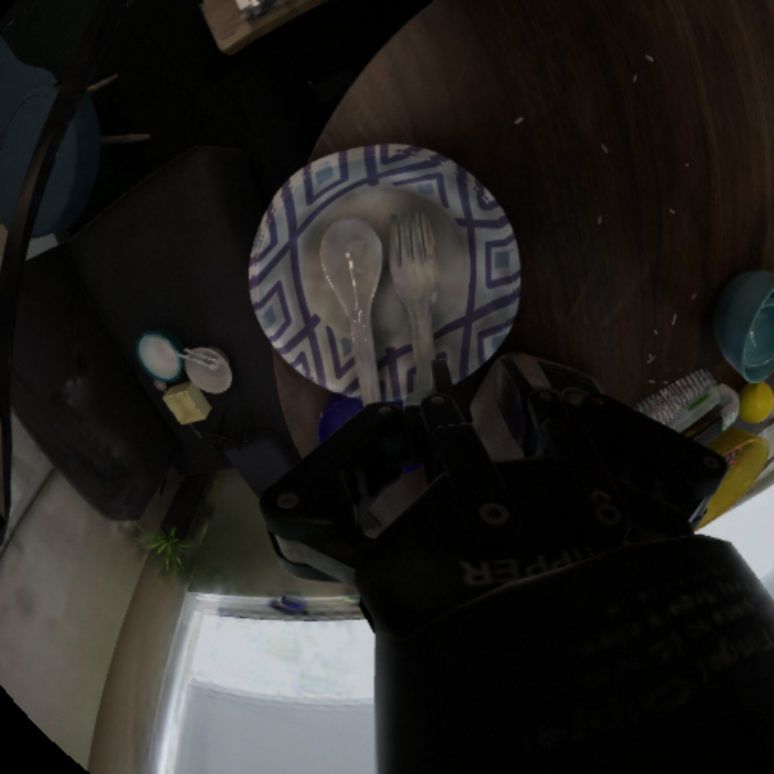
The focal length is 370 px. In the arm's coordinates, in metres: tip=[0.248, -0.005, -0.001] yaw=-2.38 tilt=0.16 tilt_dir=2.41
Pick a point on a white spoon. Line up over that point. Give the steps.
White spoon: pixel (339, 257)
Going straight down, the gripper lands at: (450, 310)
Offset right in the image: about -0.067 m
Offset up in the image: about 0.038 m
Image right, in the arm's axes = (cos(yaw), sin(yaw)) = (cos(-2.38), sin(-2.38)) = (-0.724, -0.690)
Image up, in the arm's axes = (-sin(yaw), cos(yaw)) = (0.690, -0.724)
Move = offset right * image right + offset up * image up = -0.067 * (-0.724, -0.690) + 0.038 * (0.690, -0.724) = (0.075, 0.019) m
New position = tip + move = (0.248, -0.005) + (0.075, 0.019) = (0.323, 0.014) m
Length of the move = sqrt(0.075^2 + 0.019^2) = 0.077 m
Lined up before moving (within 0.02 m)? 0.077 >= 0.02, so no
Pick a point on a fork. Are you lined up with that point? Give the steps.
Fork: pixel (422, 287)
Going straight down, the gripper lands at: (450, 310)
Offset right in the image: about -0.020 m
Offset up in the image: about 0.026 m
Image right, in the arm's axes = (cos(yaw), sin(yaw)) = (cos(-2.38), sin(-2.38)) = (-0.724, -0.690)
Image up, in the arm's axes = (-sin(yaw), cos(yaw)) = (0.690, -0.724)
Move = offset right * image right + offset up * image up = -0.020 * (-0.724, -0.690) + 0.026 * (0.690, -0.724) = (0.032, -0.005) m
New position = tip + move = (0.248, -0.005) + (0.032, -0.005) = (0.280, -0.010) m
Length of the move = sqrt(0.032^2 + (-0.005)^2) = 0.032 m
Lined up (within 0.02 m)? 0.032 >= 0.02, so no
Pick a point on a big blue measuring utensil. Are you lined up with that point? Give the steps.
Big blue measuring utensil: pixel (744, 289)
Going straight down, the gripper lands at: (450, 310)
Offset right in the image: about 0.225 m
Offset up in the image: about 0.036 m
Image right, in the arm's axes = (cos(yaw), sin(yaw)) = (cos(-2.38), sin(-2.38)) = (-0.724, -0.690)
Image up, in the arm's axes = (-sin(yaw), cos(yaw)) = (0.690, -0.724)
Move = offset right * image right + offset up * image up = 0.225 * (-0.724, -0.690) + 0.036 * (0.690, -0.724) = (-0.138, -0.181) m
New position = tip + move = (0.248, -0.005) + (-0.138, -0.181) = (0.110, -0.186) m
Length of the move = sqrt((-0.138)^2 + (-0.181)^2) = 0.228 m
Lined up (within 0.02 m)? 0.228 >= 0.02, so no
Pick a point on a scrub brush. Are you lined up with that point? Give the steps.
Scrub brush: pixel (684, 409)
Going straight down, the gripper lands at: (450, 310)
Offset right in the image: about 0.216 m
Offset up in the image: about -0.083 m
Image right, in the arm's axes = (cos(yaw), sin(yaw)) = (cos(-2.38), sin(-2.38)) = (-0.724, -0.690)
Image up, in the arm's axes = (-sin(yaw), cos(yaw)) = (0.690, -0.724)
Move = offset right * image right + offset up * image up = 0.216 * (-0.724, -0.690) + (-0.083) * (0.690, -0.724) = (-0.214, -0.089) m
New position = tip + move = (0.248, -0.005) + (-0.214, -0.089) = (0.034, -0.094) m
Length of the move = sqrt((-0.214)^2 + (-0.089)^2) = 0.232 m
Lined up (within 0.02 m)? 0.232 >= 0.02, so no
